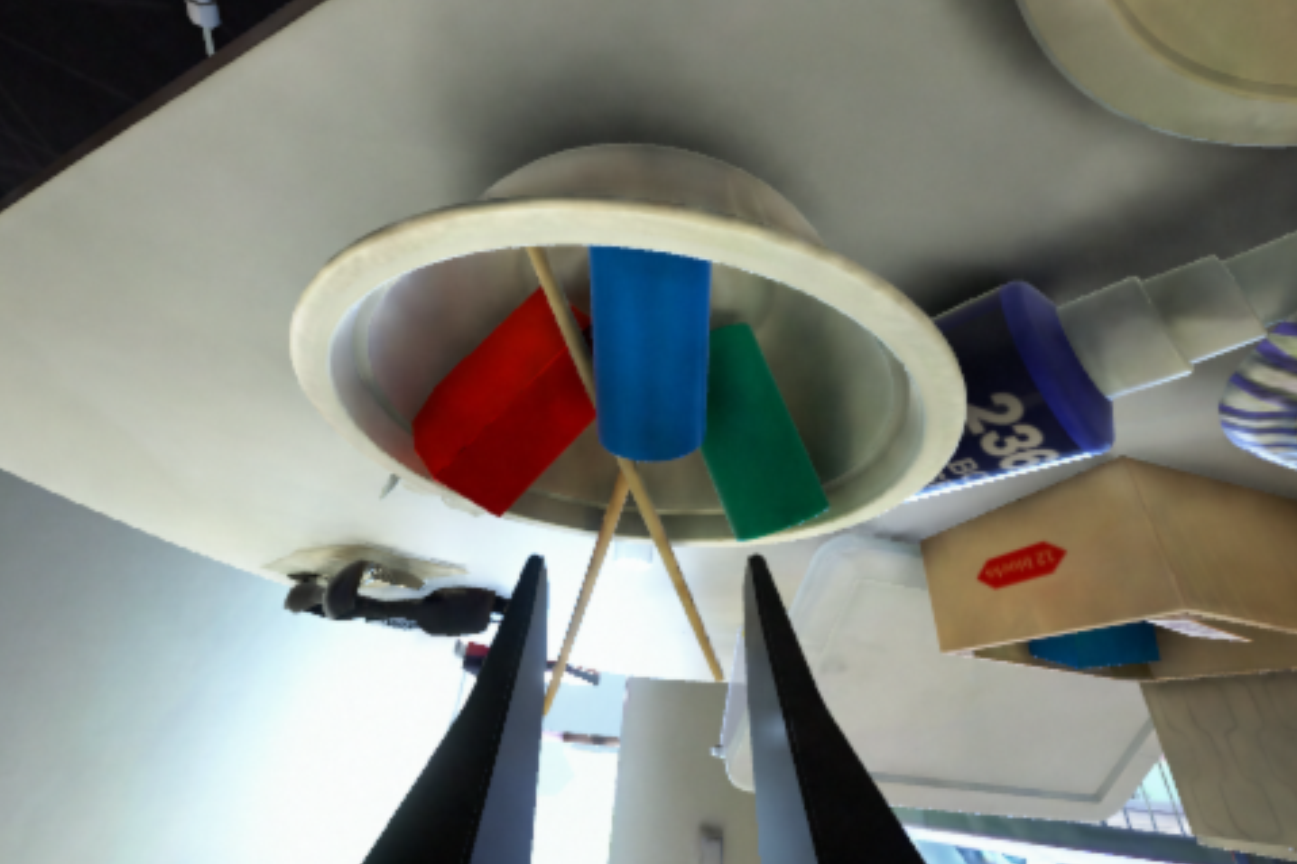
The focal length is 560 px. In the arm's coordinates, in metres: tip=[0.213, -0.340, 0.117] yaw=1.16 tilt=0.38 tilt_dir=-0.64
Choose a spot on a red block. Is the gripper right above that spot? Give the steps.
Red block: at (537, 385)
Spot straight below the gripper: (660, 412)
Gap right in the image ≈ -0.034 m
Gap up in the image ≈ -0.010 m, ignoring height (the point only appears above the landing spot because of the viewpoint)
Image right, in the arm's axes = (cos(yaw), sin(yaw)) = (cos(1.16), sin(1.16)) = (0.399, 0.917)
Image up, in the arm's axes = (-sin(yaw), cos(yaw)) = (-0.917, 0.399)
Move = gap right · image right + gap up · image up = -0.034 · (0.399, 0.917) + (-0.010) · (-0.917, 0.399) = (-0.004, -0.035) m
Target = tip + move = (0.213, -0.340) + (-0.004, -0.035) = (0.209, -0.375) m
Distance to move = √((-0.004)² + (-0.035)²) = 0.035 m
Lined up (within 0.02 m)? 0.035 ≥ 0.02, so no
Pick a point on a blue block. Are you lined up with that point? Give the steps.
Blue block: at (629, 329)
Spot straight below the gripper: (660, 412)
Gap right in the image ≈ -0.008 m
Gap up in the image ≈ 0.017 m
Image right, in the arm's axes = (cos(yaw), sin(yaw)) = (cos(1.16), sin(1.16)) = (0.399, 0.917)
Image up, in the arm's axes = (-sin(yaw), cos(yaw)) = (-0.917, 0.399)
Move = gap right · image right + gap up · image up = -0.008 · (0.399, 0.917) + 0.017 · (-0.917, 0.399) = (-0.019, -0.001) m
Target = tip + move = (0.213, -0.340) + (-0.019, -0.001) = (0.194, -0.341) m
Distance to move = √((-0.019)² + (-0.001)²) = 0.019 m
Lined up (within 0.02 m)? 0.019 < 0.02, so yes
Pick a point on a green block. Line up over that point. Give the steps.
Green block: at (770, 469)
Spot straight below the gripper: (660, 412)
Gap right in the image ≈ 0.030 m
Gap up in the image ≈ -0.025 m
Image right, in the arm's axes = (cos(yaw), sin(yaw)) = (cos(1.16), sin(1.16)) = (0.399, 0.917)
Image up, in the arm's axes = (-sin(yaw), cos(yaw)) = (-0.917, 0.399)
Move = gap right · image right + gap up · image up = 0.030 · (0.399, 0.917) + (-0.025) · (-0.917, 0.399) = (0.035, 0.018) m
Target = tip + move = (0.213, -0.340) + (0.035, 0.018) = (0.248, -0.322) m
Distance to move = √(0.035² + 0.018²) = 0.039 m
Lined up before the move (within 0.02 m)? 0.039 ≥ 0.02, so no
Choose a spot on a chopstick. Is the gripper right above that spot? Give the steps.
Chopstick: at (632, 480)
Spot straight below the gripper: (660, 412)
Gap right in the image ≈ -0.008 m
Gap up in the image ≈ -0.047 m
Image right, in the arm's axes = (cos(yaw), sin(yaw)) = (cos(1.16), sin(1.16)) = (0.399, 0.917)
Image up, in the arm's axes = (-sin(yaw), cos(yaw)) = (-0.917, 0.399)
Move = gap right · image right + gap up · image up = -0.008 · (0.399, 0.917) + (-0.047) · (-0.917, 0.399) = (0.040, -0.026) m
Target = tip + move = (0.213, -0.340) + (0.040, -0.026) = (0.253, -0.366) m
Distance to move = √(0.040² + (-0.026)²) = 0.048 m
Lined up (within 0.02 m)? 0.048 ≥ 0.02, so no
